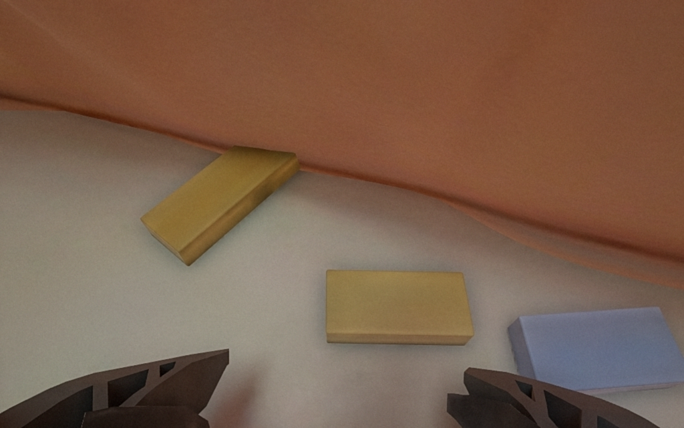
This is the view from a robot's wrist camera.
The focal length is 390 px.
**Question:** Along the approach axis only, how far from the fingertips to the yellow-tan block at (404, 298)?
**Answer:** That'd be 0.045 m.

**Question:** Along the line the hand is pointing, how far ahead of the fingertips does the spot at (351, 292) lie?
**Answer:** 0.046 m or so.

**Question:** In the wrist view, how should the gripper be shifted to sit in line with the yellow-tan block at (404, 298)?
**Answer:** Roughly 0.024 m right and 0.013 m up.

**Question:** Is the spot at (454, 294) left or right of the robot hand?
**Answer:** Right, no doubt.

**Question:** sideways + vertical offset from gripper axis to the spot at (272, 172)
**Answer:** Just 0.036 m left and 0.063 m up.

